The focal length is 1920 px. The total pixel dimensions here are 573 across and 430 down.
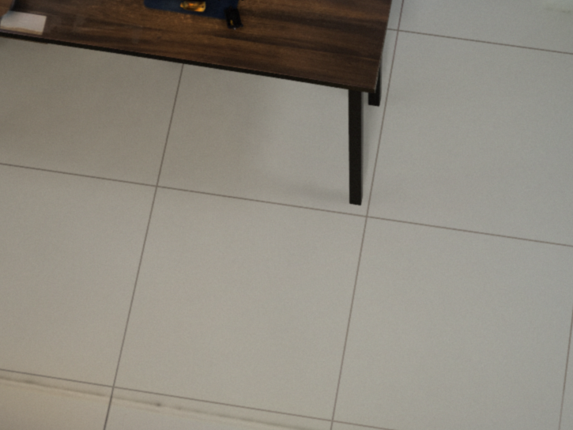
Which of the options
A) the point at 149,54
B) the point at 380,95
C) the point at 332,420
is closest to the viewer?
the point at 149,54

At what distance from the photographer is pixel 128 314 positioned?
16.529ft

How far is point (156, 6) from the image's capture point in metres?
4.525

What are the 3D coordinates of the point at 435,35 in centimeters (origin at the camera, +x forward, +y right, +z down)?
(533.5, 41.5, -50.0)

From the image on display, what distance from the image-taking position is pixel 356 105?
4.594 meters

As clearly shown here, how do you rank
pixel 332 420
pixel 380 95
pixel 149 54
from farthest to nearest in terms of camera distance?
1. pixel 380 95
2. pixel 332 420
3. pixel 149 54

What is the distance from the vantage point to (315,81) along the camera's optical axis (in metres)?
4.445

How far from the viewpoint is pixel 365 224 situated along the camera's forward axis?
5.116m

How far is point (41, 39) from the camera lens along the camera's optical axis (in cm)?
451.0

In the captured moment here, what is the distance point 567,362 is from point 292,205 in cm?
84.2

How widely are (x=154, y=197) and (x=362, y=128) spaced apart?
71.2 centimetres

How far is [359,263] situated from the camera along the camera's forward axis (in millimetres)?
5073

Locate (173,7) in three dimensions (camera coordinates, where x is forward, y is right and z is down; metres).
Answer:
(4.523, -0.266, -0.489)

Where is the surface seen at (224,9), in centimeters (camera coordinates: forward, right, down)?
(449.1, -14.6, -48.0)

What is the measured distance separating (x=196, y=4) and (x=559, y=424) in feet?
4.651

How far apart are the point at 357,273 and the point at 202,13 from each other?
91.8 cm

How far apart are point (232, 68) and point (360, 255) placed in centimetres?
82.8

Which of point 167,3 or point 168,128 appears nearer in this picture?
point 167,3

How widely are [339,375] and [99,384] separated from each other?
619 mm

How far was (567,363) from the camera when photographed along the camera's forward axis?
494.3 centimetres

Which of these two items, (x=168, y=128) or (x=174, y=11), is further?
(x=168, y=128)

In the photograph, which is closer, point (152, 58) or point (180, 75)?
point (152, 58)

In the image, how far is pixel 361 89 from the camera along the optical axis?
14.556 ft
